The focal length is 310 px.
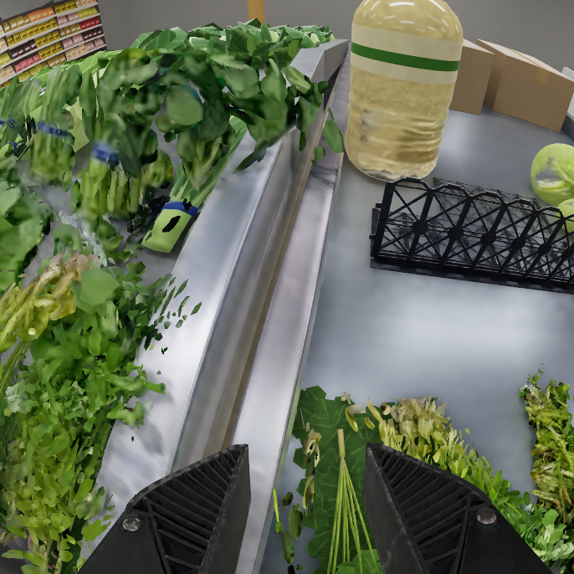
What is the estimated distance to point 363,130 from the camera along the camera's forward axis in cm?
41.2

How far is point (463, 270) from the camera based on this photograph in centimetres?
35.0

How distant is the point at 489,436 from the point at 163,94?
452 mm

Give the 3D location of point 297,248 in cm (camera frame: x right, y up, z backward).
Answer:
(1.0, 3.7, -30.4)

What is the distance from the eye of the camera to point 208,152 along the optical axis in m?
0.30

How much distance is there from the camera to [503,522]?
0.145 ft

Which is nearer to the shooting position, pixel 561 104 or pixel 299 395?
pixel 299 395

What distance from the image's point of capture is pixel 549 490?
0.564 ft

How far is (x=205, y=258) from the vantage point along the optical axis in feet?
0.74

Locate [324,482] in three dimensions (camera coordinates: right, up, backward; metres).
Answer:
(0.029, -0.166, -0.226)

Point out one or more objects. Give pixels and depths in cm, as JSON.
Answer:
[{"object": "cilantro plant", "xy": [414, 419], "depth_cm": 23.9}, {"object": "black plastic lattice divider", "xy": [439, 268], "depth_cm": 35.4}, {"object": "oil bottle", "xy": [427, 45], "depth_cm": 27.0}]

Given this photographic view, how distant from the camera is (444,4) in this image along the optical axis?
0.24 m

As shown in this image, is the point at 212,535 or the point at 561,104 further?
the point at 561,104

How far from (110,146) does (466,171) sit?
0.58 m

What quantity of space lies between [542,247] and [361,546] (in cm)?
37.1

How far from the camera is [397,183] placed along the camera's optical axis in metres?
0.28

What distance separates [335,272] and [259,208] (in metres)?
0.14
